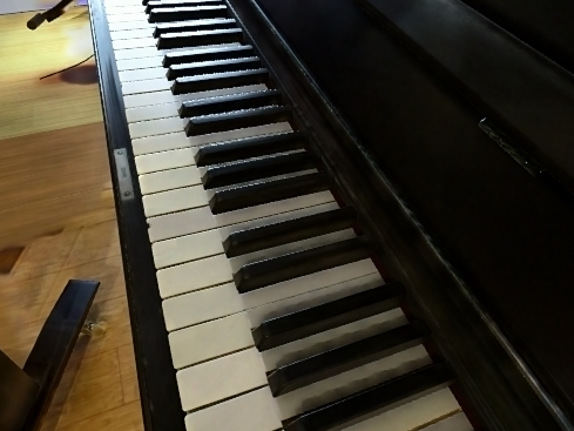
How far away from the viewer does the spot at <520, 15> sit? Reply in plain English.
Answer: Roughly 22.4 centimeters from the viewpoint.
Tell me if the spot at <549, 416> is farther away than the spot at <349, 75>. Write 1 for yes and 0 for no.
Answer: 0
What depth would a depth sensor at the camera report for the spot at <528, 33>? Reply in plain English.
Answer: 21.9 centimeters from the camera.
What's the range from the camera to the spot at <223, 408>? Reply in plain English.
Answer: Roughly 22.5 centimeters.
Next, the distance between the spot at <223, 408> and the spot at <349, 75>. Reply in plain English.
Answer: Looks like 22.8 centimeters.
